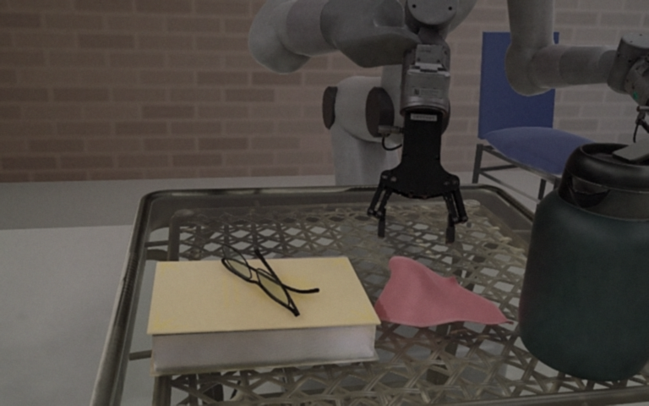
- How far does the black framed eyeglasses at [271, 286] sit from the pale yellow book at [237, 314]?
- 4.5 centimeters
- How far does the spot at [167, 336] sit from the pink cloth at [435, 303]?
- 29.2 centimeters
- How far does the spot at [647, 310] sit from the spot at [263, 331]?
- 36.4 centimeters
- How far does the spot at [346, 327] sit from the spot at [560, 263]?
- 21.5 centimeters
